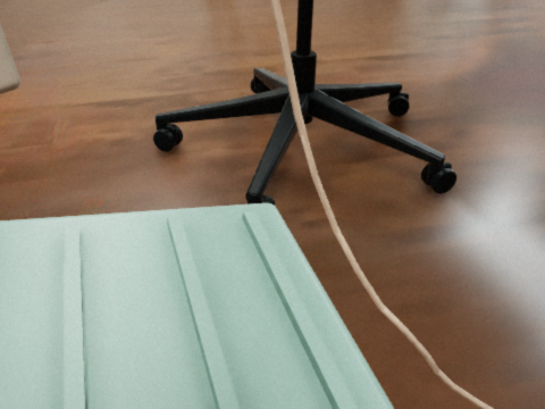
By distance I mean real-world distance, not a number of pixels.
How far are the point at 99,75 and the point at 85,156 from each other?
0.551 metres

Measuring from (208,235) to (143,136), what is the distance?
1.139 metres

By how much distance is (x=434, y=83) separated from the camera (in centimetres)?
153.0

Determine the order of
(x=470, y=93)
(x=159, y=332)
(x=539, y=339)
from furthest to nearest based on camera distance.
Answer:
(x=470, y=93), (x=539, y=339), (x=159, y=332)

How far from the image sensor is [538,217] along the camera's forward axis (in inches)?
37.61

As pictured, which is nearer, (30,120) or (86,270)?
(86,270)

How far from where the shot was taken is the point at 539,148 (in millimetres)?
1185

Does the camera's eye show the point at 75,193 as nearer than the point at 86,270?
No

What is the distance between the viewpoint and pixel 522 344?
27.73 inches

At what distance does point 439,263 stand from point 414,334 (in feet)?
0.579

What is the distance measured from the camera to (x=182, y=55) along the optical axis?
1.756m

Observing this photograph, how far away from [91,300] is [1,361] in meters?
0.024

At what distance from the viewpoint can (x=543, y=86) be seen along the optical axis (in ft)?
4.939

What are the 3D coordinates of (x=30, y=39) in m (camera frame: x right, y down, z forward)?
(-0.972, -0.662, 1.917)

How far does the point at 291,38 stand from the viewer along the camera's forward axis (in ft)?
6.315

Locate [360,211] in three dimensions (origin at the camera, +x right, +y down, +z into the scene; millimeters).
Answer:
(176, 15, 969)

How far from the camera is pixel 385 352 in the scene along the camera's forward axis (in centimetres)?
69.1
